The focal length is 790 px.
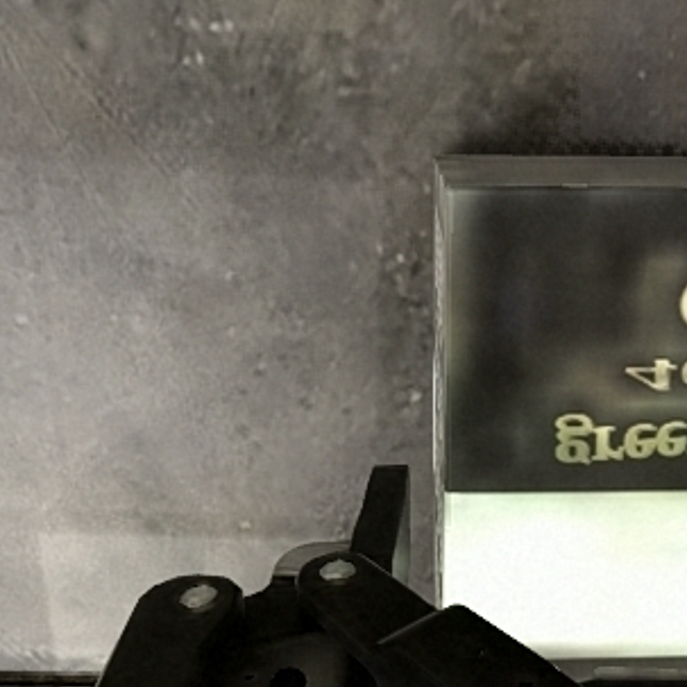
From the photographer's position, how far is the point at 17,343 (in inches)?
9.52

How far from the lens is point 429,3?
0.207 meters

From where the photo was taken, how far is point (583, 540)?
0.488 feet

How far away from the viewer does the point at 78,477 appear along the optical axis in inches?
9.94

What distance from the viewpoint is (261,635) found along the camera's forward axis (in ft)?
0.352

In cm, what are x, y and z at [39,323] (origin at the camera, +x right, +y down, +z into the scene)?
(-8.3, -0.4, 24.0)

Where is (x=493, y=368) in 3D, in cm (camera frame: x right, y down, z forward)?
(2.8, 0.5, 14.1)

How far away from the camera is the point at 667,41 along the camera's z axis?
8.01 inches

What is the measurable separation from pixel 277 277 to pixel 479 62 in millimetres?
79

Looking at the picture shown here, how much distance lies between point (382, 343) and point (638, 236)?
4.30 inches

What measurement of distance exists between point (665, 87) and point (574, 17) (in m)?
0.030

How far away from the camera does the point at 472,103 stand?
0.697ft

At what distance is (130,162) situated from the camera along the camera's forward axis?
22.5 centimetres

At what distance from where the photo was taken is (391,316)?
0.230 metres

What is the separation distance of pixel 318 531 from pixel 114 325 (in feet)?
0.284

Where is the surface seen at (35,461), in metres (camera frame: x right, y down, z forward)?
(-0.091, 0.037, 0.252)
